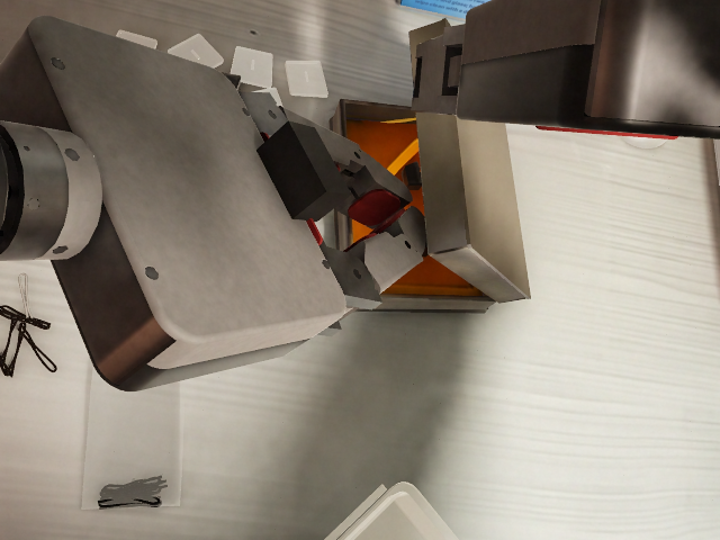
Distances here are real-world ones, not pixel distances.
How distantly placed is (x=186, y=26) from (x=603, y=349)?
0.451 metres

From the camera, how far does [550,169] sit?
2.026 feet

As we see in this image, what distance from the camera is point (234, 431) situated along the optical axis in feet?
1.539

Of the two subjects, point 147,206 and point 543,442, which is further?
point 543,442

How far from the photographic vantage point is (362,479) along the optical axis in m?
0.479

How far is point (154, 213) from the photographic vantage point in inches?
9.48

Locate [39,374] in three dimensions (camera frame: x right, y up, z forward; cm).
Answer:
(-21.7, -7.0, 45.1)

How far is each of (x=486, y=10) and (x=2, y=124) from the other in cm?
16.3

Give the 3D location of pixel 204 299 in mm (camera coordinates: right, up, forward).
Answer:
(-55, -11, 236)

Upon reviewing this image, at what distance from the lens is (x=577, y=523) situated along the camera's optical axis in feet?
1.664

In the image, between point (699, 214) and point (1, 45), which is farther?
point (699, 214)

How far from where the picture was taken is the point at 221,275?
25.0 centimetres

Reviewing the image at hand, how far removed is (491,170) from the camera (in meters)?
0.496

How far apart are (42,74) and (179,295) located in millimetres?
98

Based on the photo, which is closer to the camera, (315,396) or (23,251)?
(23,251)

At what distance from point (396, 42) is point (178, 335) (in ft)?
1.569

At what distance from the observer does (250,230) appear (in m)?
0.281

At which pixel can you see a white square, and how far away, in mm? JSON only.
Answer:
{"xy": [302, 71], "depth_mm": 581}
